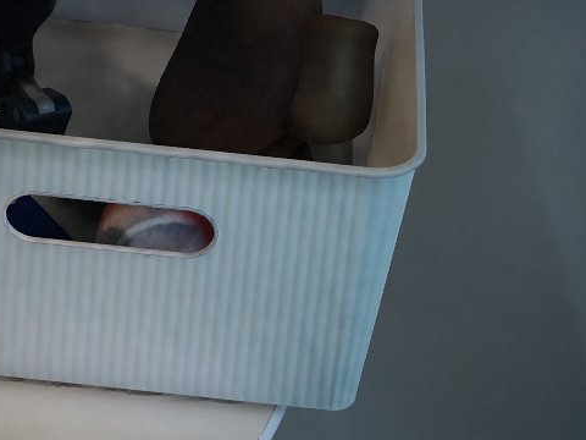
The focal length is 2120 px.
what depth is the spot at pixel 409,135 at 105.4 centimeters
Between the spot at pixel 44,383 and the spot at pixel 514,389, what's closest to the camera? the spot at pixel 44,383
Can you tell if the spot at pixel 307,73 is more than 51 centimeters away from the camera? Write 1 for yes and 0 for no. 1
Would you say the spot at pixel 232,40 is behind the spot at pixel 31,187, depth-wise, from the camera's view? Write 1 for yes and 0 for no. 1
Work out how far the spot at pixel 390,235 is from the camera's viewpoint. 103.4 centimeters
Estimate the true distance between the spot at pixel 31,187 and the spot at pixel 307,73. 22.9 centimeters
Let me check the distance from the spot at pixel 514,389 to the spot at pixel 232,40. 60.8 centimeters
